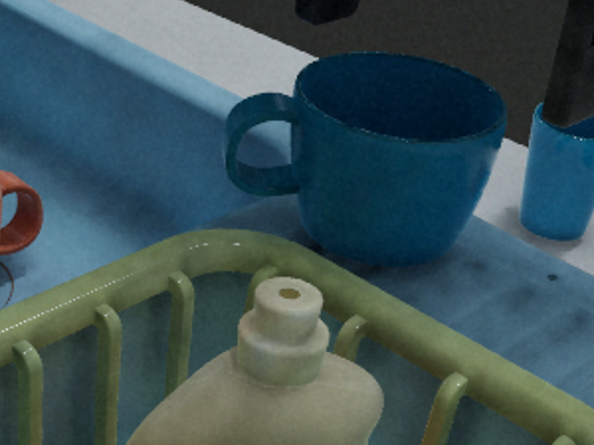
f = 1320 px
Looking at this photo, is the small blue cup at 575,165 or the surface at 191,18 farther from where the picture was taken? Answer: The surface at 191,18.
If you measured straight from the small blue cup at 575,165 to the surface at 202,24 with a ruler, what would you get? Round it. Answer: Roughly 28 cm.
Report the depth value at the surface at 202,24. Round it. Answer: Roughly 78 cm.
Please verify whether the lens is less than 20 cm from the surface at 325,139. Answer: No.
